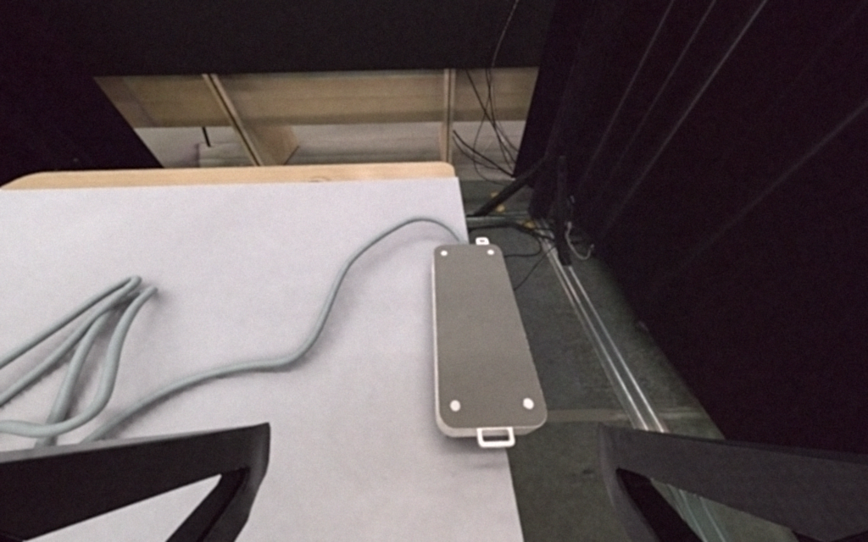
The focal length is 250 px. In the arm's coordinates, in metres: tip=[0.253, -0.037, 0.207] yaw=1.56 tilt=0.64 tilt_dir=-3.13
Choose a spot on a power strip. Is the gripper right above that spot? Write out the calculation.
Power strip: at (474, 311)
Where the gripper would land: (434, 473)
Error right in the image ~ 0.033 m
Error up in the image ~ 0.104 m
Image right, in the arm's axes = (cos(yaw), sin(yaw)) = (cos(1.56), sin(1.56)) = (0.011, 1.000)
Image up, in the arm's axes = (-sin(yaw), cos(yaw)) = (-1.000, 0.011)
Move = error right * image right + error up * image up = 0.033 * (0.011, 1.000) + 0.104 * (-1.000, 0.011) = (-0.104, 0.034) m
Target = tip + move = (0.253, -0.037) + (-0.104, 0.034) = (0.149, -0.003) m
Distance to move = sqrt((-0.104)**2 + 0.034**2) = 0.109 m
Lined up (within 0.02 m)? 0.109 >= 0.02, so no
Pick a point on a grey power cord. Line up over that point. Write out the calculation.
Grey power cord: at (91, 324)
Where the gripper would land: (434, 473)
Error right in the image ~ -0.305 m
Error up in the image ~ 0.102 m
Image right, in the arm's axes = (cos(yaw), sin(yaw)) = (cos(1.56), sin(1.56)) = (0.011, 1.000)
Image up, in the arm's axes = (-sin(yaw), cos(yaw)) = (-1.000, 0.011)
Move = error right * image right + error up * image up = -0.305 * (0.011, 1.000) + 0.102 * (-1.000, 0.011) = (-0.105, -0.304) m
Target = tip + move = (0.253, -0.037) + (-0.105, -0.304) = (0.148, -0.341) m
Distance to move = sqrt((-0.105)**2 + (-0.304)**2) = 0.322 m
Lined up to begin with (within 0.02 m)? 0.322 >= 0.02, so no
